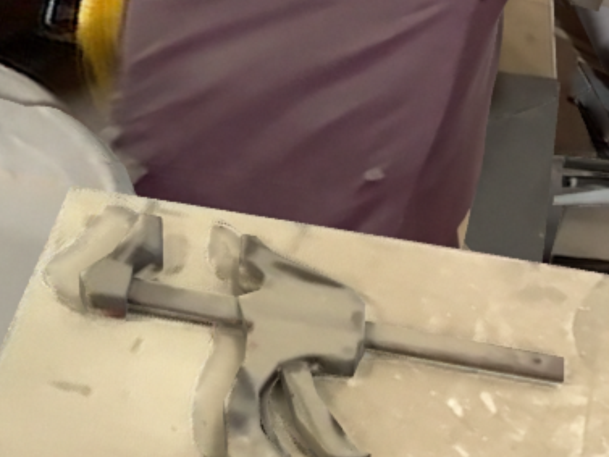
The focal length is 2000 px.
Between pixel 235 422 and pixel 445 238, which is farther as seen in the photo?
pixel 445 238

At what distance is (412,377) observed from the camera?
1308 millimetres

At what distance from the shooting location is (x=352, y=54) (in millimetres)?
1682

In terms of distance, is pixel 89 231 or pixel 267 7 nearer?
pixel 89 231

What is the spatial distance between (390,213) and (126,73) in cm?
26.8

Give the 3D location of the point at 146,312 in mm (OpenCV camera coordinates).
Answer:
(-105, 56, 1338)

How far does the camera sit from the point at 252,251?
1352mm

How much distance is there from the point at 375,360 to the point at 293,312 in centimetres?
6.3

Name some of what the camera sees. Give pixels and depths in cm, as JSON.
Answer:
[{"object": "dusty bar clamp", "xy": [280, 339], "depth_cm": 129.7}]

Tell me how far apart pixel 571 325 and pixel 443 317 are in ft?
0.28

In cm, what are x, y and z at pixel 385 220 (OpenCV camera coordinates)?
(7.2, -0.7, 179.1)

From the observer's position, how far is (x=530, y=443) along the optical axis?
1.27 meters

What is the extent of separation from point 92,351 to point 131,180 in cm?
45.3

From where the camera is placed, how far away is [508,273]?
137.6 cm

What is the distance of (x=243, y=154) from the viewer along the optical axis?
1755 mm

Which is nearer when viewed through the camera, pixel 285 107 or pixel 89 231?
pixel 89 231

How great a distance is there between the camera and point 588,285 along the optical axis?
1.37 metres

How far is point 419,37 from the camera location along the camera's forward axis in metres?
1.66
